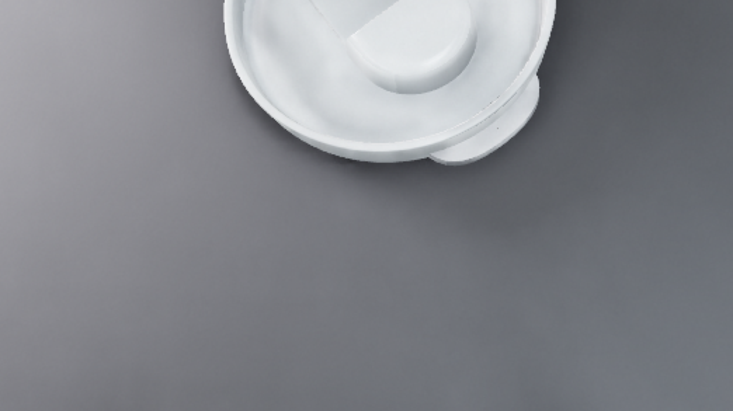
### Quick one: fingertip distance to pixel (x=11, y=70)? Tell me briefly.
20.3 cm from the fingertips.

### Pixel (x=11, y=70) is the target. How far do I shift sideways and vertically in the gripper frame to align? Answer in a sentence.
Go 12.0 cm to the left and 1.9 cm down.

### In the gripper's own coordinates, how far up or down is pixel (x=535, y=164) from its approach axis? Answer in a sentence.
The up/down offset of pixel (x=535, y=164) from the tool axis, in the end effector's frame, is 2.3 cm down.

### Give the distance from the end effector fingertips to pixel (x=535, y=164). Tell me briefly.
approx 11.6 cm

